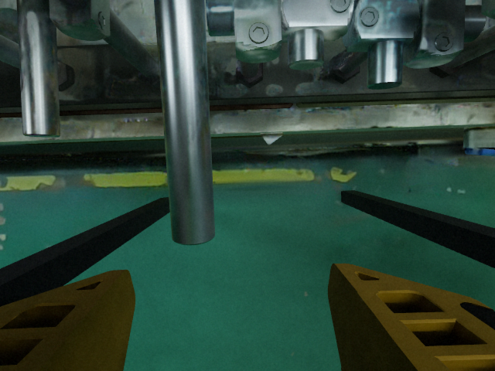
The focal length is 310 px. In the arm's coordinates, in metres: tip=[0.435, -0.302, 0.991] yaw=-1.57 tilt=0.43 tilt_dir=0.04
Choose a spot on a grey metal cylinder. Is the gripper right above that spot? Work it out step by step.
Grey metal cylinder: pixel (182, 56)
Where the gripper would land: (242, 171)
Gap right in the image ≈ -0.024 m
Gap up in the image ≈ 0.085 m
Image right, in the arm's axes = (cos(yaw), sin(yaw)) = (cos(-1.57), sin(-1.57)) = (0.001, -1.000)
Image up, in the arm's axes = (-sin(yaw), cos(yaw)) = (1.000, 0.001)
Move = gap right × image right + gap up × image up = -0.024 × (0.001, -1.000) + 0.085 × (1.000, 0.001) = (0.085, 0.024) m
New position = tip + move = (0.435, -0.302) + (0.085, 0.024) = (0.520, -0.278) m
Length of the move = √(0.085² + 0.024²) = 0.088 m
Lined up (within 0.02 m)? 0.088 ≥ 0.02, so no
